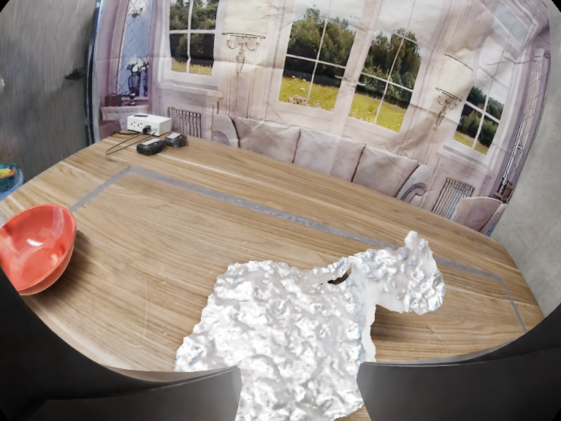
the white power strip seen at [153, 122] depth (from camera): 60.4 centimetres.
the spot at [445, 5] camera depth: 32.2 centimetres.
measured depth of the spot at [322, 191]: 57.9 centimetres.
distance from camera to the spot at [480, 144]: 54.7 centimetres.
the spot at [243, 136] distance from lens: 66.2 centimetres.
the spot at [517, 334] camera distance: 29.4 centimetres.
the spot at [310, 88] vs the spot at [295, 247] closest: The spot at [295, 247].
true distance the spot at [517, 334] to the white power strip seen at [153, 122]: 113.0 centimetres.
